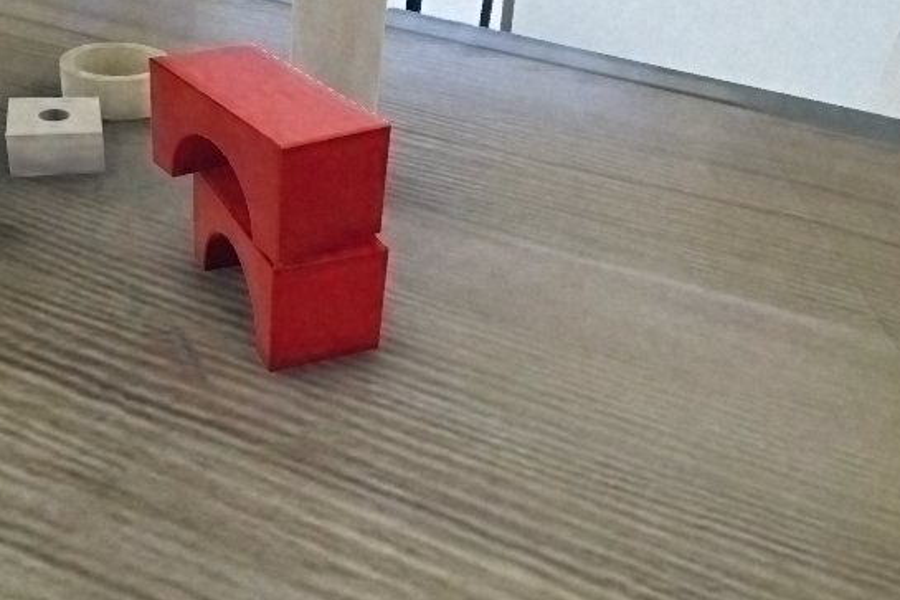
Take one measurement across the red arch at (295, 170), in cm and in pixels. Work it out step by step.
Physical span ≈ 6.7 cm
Endpoints: (150, 87), (381, 219)
Span in the image = √((381 − 150)² + (219 − 87)²) = 266 px
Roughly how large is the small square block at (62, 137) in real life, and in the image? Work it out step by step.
Physical span ≈ 2.8 cm
Endpoints: (6, 137), (101, 137)
Span in the image = 101 − 6 = 95 px
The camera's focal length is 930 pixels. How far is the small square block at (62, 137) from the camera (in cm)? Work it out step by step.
Distance = focal length × physical span / span in the image = 930 × 2.8 / 95 = 27.4 cm
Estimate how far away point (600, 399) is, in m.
0.229
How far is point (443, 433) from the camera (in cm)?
21.2
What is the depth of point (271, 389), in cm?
21.9
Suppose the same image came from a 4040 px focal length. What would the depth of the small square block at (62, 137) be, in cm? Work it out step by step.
Distance = focal length × physical span / span in the image = 4040 × 2.8 / 95 = 119.1 cm
